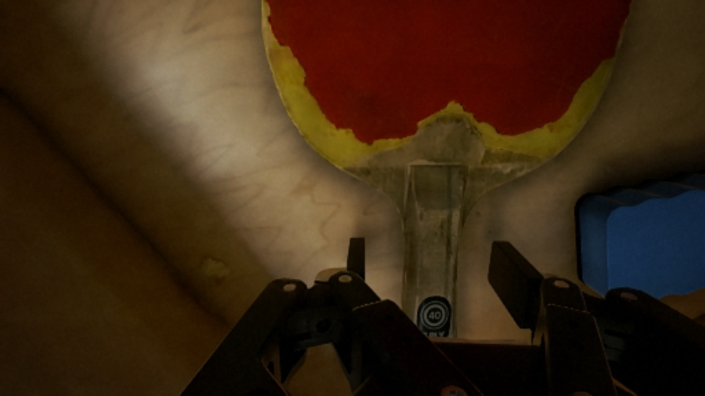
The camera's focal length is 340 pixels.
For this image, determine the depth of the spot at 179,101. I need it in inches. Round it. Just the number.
6
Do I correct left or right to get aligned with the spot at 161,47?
left
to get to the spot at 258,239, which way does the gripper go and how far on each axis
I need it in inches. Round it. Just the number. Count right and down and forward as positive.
[-3, +0, +0]
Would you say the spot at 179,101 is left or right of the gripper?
left
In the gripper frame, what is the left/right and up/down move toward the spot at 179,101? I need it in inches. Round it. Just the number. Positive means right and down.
[-5, -3]
